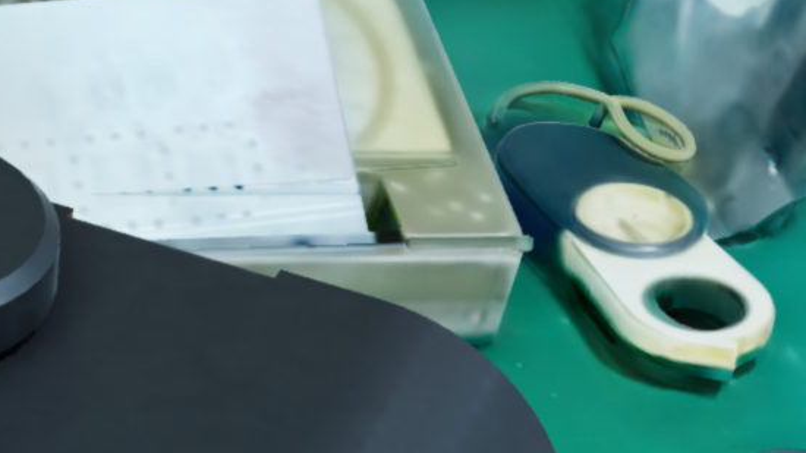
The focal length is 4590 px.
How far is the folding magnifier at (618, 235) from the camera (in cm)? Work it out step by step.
Actual size ≈ 3.9 cm
Edge pixels: (539, 274), (701, 195)
Size in pixels = √((701 - 539)² + (274 - 195)²) = 180 px
Depth = focal length × actual size / size in pixels = 4590 × 3.9 / 180 = 99.5 cm
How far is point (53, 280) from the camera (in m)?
0.579
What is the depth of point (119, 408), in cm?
56.7
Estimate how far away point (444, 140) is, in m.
0.965
